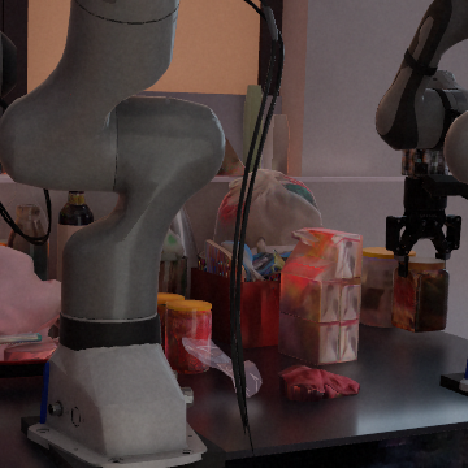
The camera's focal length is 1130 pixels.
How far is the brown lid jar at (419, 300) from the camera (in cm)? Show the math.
Physical size ≈ 10.7 cm
Edges: (418, 332), (421, 270)
Apparent size = √((421 − 418)² + (332 − 270)²) = 62 px
Depth = focal length × physical size / apparent size = 1130 × 10.7 / 62 = 195.0 cm
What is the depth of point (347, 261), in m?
1.719
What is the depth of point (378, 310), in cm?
201.3
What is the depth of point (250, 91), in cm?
237.3
